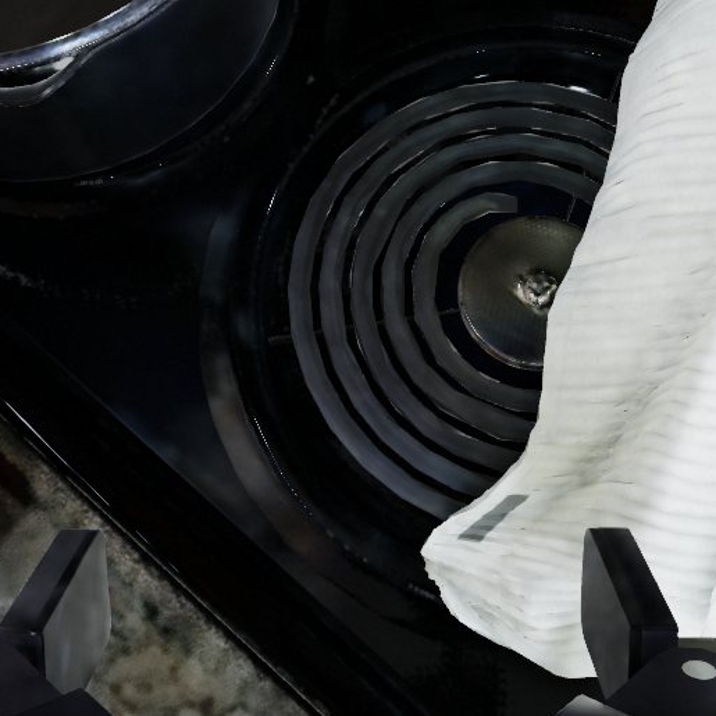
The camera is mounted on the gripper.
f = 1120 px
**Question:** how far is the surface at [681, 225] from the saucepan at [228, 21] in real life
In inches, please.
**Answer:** roughly 7.0 inches

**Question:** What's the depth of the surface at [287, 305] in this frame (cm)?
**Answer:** roughly 44.7 centimetres

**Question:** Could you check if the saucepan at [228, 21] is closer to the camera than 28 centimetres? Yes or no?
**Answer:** no

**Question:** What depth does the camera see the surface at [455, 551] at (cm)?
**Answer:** roughly 39.2 centimetres

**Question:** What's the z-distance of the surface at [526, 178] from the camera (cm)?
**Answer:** roughly 43.5 centimetres

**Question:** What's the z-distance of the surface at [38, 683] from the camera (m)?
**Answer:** roughly 0.153 metres

